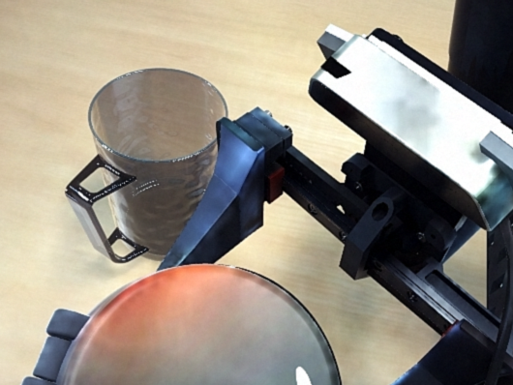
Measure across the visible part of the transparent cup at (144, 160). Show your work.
Real size ≈ 12.3 cm
Endpoints: (115, 263), (172, 68)
Apparent size = √((172 − 115)² + (263 − 68)²) = 203 px
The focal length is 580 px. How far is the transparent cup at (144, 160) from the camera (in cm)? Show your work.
Distance from the camera = focal length × real size / apparent size = 580 × 12.3 / 203 = 35.1 cm
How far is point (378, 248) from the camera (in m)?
0.254
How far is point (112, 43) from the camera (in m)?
0.517
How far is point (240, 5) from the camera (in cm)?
56.7
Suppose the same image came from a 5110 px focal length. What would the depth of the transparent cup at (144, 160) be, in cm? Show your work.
Distance from the camera = focal length × real size / apparent size = 5110 × 12.3 / 203 = 309.6 cm
